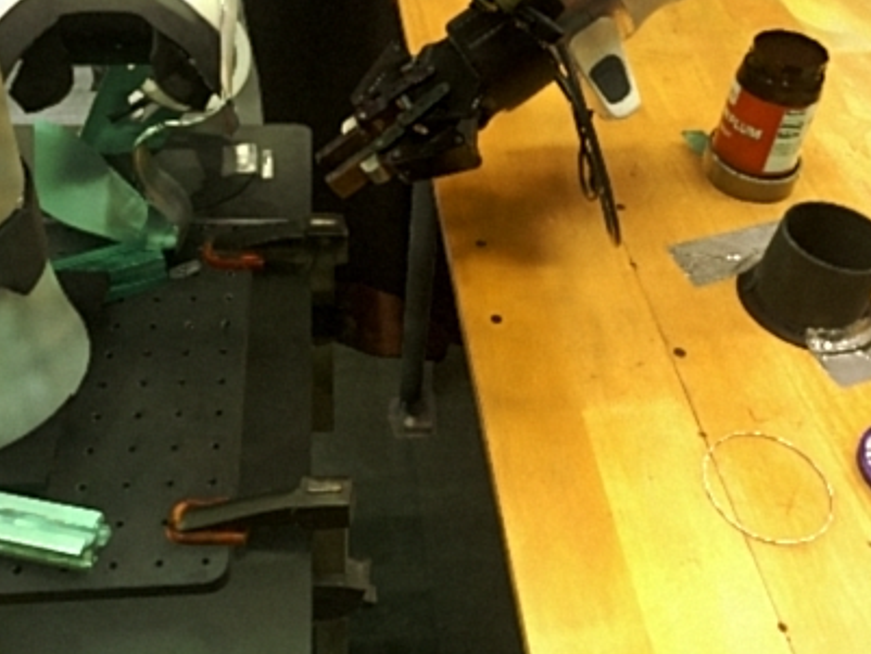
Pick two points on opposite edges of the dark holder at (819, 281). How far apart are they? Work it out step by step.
True size ≈ 11.4 cm
Opposite edges: (777, 338), (869, 217)
Size in pixels = sqrt((869 - 777)^2 + (338 - 217)^2) = 152 px
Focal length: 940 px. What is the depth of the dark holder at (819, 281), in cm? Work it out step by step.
Distance = focal length * true size / size in pixels = 940 * 11.4 / 152 = 70.5 cm
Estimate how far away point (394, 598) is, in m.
1.401
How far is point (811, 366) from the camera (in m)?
0.666
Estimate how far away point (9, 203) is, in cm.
49.1
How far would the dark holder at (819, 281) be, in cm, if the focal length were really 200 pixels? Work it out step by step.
Distance = focal length * true size / size in pixels = 200 * 11.4 / 152 = 15.0 cm
